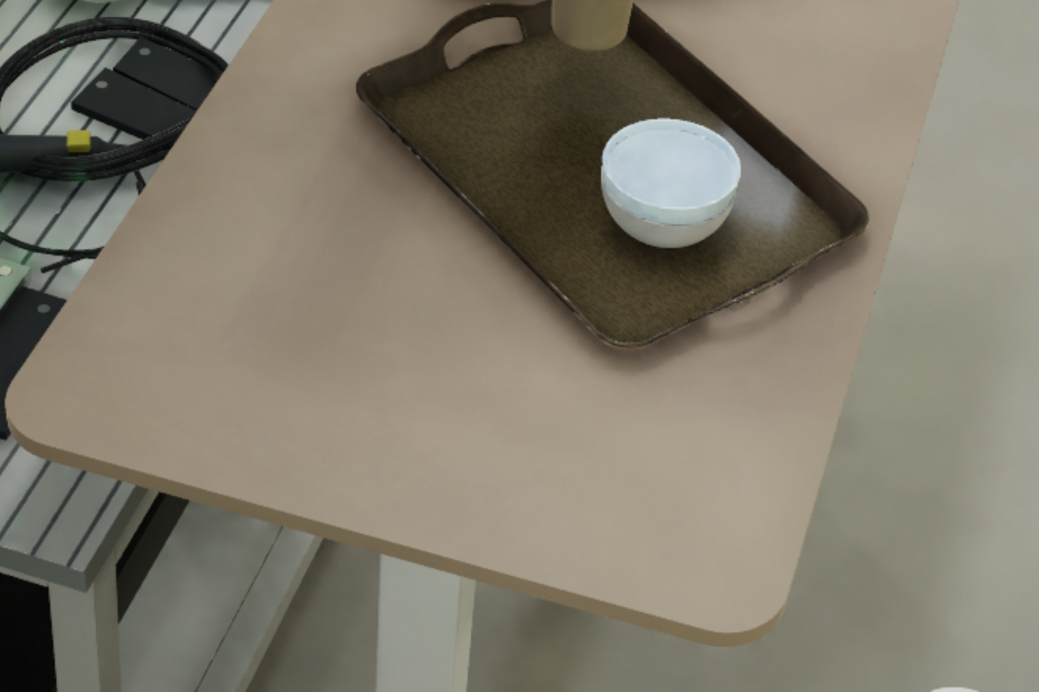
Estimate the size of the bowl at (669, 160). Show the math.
Actual size ≈ 11.5 cm
Edge pixels: (603, 171), (740, 171)
Size in pixels = 740 - 603 = 137 px
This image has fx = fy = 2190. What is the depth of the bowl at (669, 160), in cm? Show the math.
Depth = focal length * actual size / size in pixels = 2190 * 11.5 / 137 = 183.8 cm
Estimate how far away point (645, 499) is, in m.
1.64
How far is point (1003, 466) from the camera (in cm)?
293.1
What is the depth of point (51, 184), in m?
2.00
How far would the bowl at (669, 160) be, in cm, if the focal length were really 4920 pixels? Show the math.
Depth = focal length * actual size / size in pixels = 4920 * 11.5 / 137 = 413.0 cm
